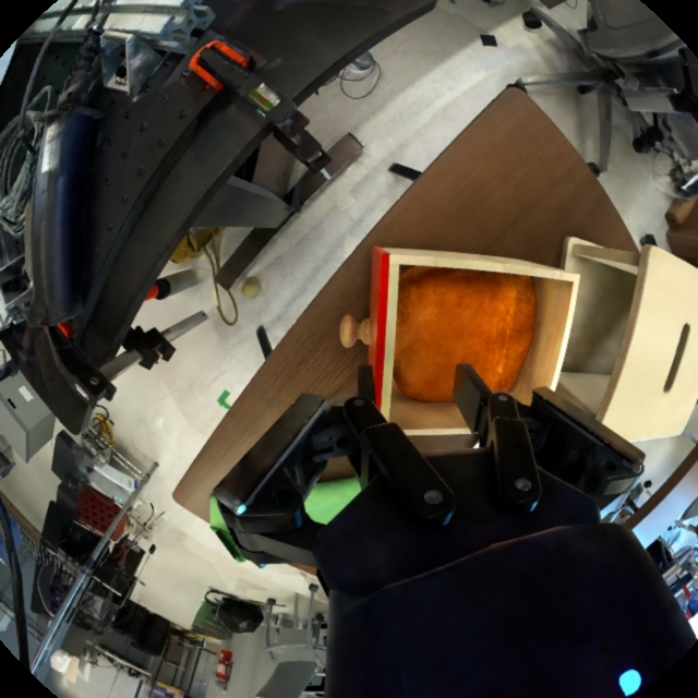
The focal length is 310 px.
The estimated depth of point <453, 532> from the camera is 64 millimetres.
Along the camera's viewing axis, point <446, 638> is 26 millimetres out.
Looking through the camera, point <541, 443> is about 115 millimetres away.
